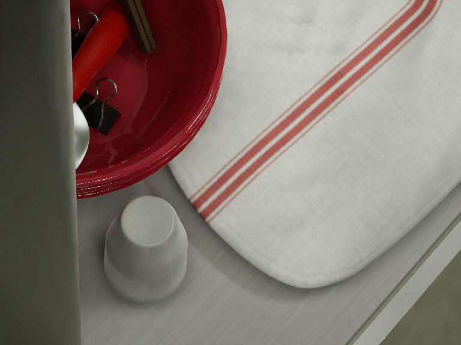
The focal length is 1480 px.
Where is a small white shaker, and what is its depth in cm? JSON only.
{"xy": [150, 245], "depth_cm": 68.6}
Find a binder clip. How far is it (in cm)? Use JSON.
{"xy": [99, 115], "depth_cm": 75.6}
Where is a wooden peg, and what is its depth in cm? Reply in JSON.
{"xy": [144, 36], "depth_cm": 76.1}
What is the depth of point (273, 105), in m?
0.767
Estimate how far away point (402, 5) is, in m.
0.791
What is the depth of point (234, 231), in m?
0.743
